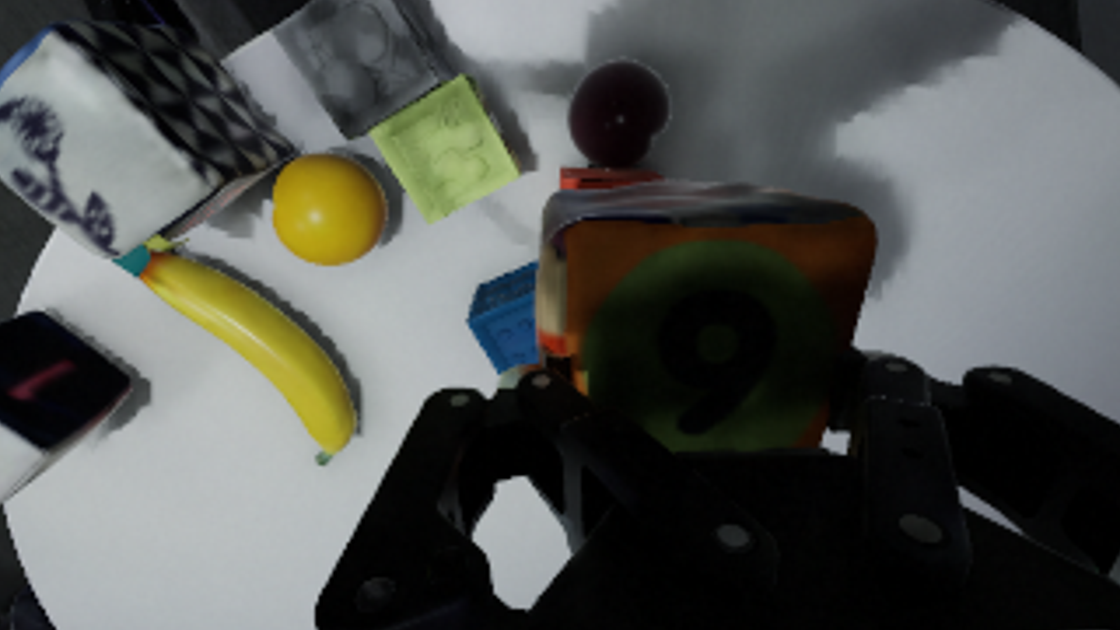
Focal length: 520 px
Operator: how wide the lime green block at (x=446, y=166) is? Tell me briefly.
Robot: 5.7 centimeters
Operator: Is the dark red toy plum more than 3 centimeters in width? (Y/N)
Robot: Y
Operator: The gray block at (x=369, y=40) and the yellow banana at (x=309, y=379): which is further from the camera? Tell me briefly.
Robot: I think the yellow banana.
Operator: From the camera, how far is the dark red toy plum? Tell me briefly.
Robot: Its depth is about 25.3 centimeters.
